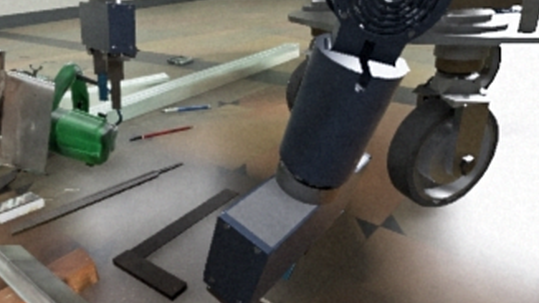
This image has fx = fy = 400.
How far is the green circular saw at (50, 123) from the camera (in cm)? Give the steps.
Real size ≈ 22.4 cm
Edge pixels: (42, 173), (61, 68)
Size in the image = √((61 − 42)² + (173 − 68)²) = 107 px
Distance from the camera = focal length × real size ÷ size in the image = 400 × 22.4 ÷ 107 = 83.7 cm
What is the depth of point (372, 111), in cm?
23.5
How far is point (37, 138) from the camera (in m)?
0.790
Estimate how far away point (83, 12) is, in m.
0.700
